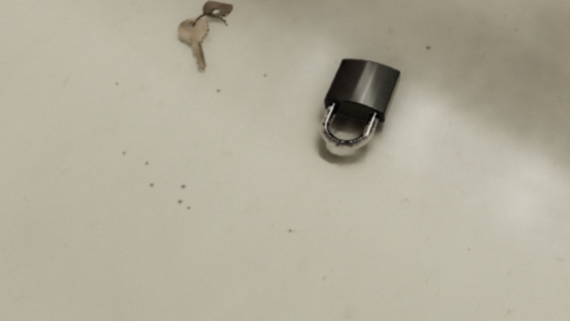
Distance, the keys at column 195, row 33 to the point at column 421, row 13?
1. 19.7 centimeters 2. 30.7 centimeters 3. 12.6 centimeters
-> 3
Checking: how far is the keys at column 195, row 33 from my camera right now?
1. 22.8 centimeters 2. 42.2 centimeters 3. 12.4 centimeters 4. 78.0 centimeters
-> 2
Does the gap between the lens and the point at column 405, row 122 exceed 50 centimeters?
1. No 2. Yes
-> 1
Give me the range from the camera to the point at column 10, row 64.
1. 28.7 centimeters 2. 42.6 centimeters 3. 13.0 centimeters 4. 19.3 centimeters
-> 2
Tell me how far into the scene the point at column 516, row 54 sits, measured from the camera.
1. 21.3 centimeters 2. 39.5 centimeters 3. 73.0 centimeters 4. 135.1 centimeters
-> 2
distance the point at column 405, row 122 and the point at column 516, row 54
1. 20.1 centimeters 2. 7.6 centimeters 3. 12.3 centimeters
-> 2
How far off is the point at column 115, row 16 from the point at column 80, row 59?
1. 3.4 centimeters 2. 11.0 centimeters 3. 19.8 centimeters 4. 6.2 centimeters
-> 1
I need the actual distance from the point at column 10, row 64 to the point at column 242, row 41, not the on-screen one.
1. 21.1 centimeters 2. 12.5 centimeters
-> 2
